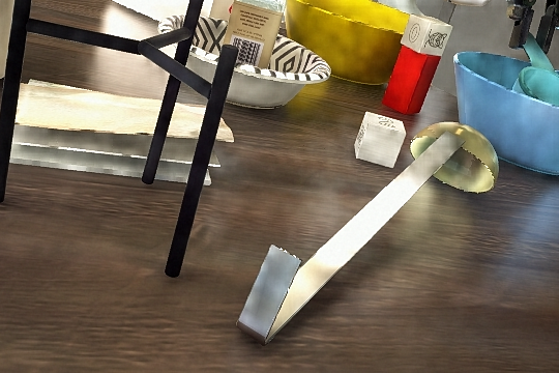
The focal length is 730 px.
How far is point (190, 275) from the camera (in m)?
0.349
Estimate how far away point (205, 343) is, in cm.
30.4
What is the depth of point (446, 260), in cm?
43.6
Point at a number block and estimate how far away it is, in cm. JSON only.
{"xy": [374, 148], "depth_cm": 55.2}
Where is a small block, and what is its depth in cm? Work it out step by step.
Position in the image: (416, 33)
Opposite edges: (405, 27), (447, 43)
Span in the image = sqrt((447 - 405)^2 + (43 - 27)^2) = 45 px
True span ≈ 4.1 cm
Distance from the camera = focal length * true span / span in the image = 730 * 4.1 / 45 = 66.5 cm
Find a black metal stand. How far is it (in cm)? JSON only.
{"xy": [216, 107], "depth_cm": 30.4}
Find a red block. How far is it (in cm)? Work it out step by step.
Position in the image: (415, 76)
Opposite edges: (399, 111), (420, 53)
Span in the image = sqrt((420 - 399)^2 + (111 - 53)^2) = 62 px
True span ≈ 5.8 cm
Distance from the camera = focal length * true span / span in the image = 730 * 5.8 / 62 = 68.3 cm
